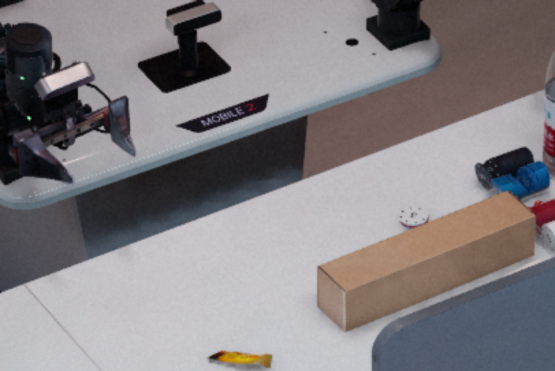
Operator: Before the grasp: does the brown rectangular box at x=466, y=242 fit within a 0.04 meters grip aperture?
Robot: no
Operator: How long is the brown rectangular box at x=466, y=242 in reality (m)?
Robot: 0.31 meters end to end.
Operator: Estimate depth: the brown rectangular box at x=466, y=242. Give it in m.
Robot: Looks like 4.28 meters.
